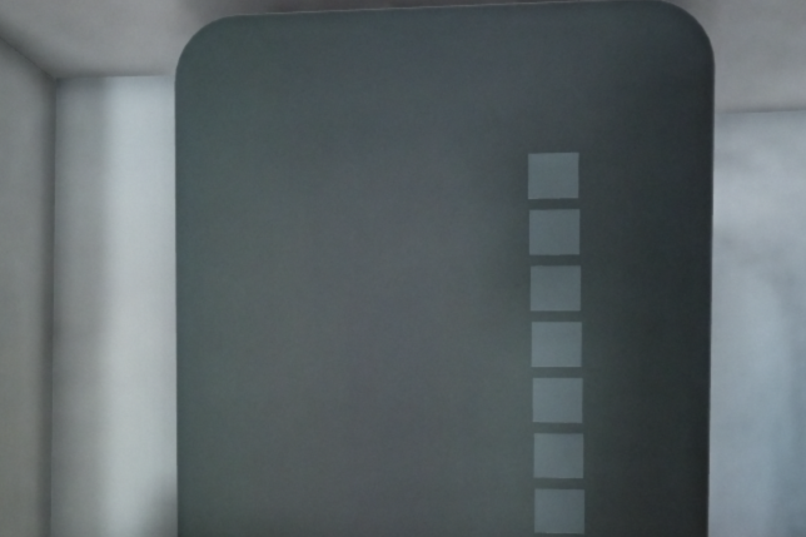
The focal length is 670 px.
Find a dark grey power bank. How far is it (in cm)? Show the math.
Location: (462, 210)
Edges: (176, 429), (709, 421)
Apparent size = √((709 − 176)² + (429 − 421)²) = 533 px
Physical size ≈ 6.8 cm
Distance = focal length × physical size ÷ apparent size = 670 × 6.8 ÷ 533 = 8.5 cm
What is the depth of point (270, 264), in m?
0.086
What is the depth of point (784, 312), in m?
0.143
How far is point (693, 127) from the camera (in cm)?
8.2
